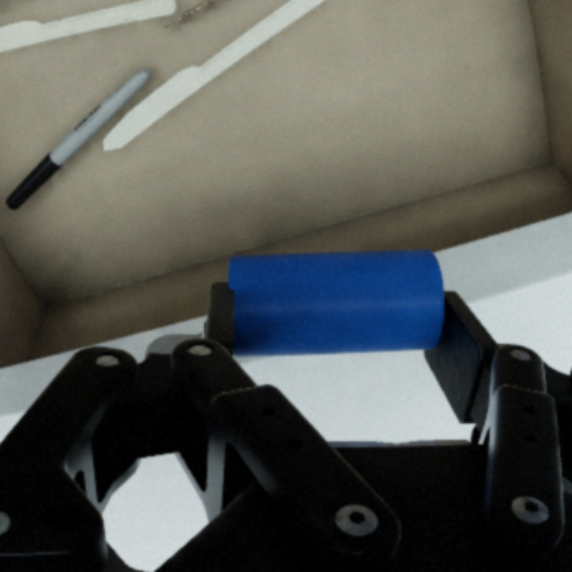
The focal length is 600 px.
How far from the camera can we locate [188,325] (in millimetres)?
272

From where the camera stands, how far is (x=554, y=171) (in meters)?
0.369

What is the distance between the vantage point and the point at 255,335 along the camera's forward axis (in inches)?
6.20

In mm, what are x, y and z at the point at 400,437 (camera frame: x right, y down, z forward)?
(55, 71, 274)

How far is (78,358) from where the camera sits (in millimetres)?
113

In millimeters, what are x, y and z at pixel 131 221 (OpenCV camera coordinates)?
(-105, -44, 396)

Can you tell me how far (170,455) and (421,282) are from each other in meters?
0.171

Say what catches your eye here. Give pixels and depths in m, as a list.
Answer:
- grey pen [113, 102]: 0.332 m
- blue cylinder block [376, 314]: 0.157 m

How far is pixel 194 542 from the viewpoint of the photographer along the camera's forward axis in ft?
0.255

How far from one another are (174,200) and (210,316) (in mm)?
260

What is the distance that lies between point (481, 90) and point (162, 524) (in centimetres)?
32.3

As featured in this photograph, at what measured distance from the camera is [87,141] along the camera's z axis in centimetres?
35.8

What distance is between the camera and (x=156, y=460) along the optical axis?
27.8 cm

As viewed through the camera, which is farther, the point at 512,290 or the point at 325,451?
the point at 512,290

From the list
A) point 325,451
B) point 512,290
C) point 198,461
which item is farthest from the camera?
point 512,290

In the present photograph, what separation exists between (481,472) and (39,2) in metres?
0.334

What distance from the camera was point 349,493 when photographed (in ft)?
0.262

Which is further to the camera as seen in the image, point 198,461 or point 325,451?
point 198,461
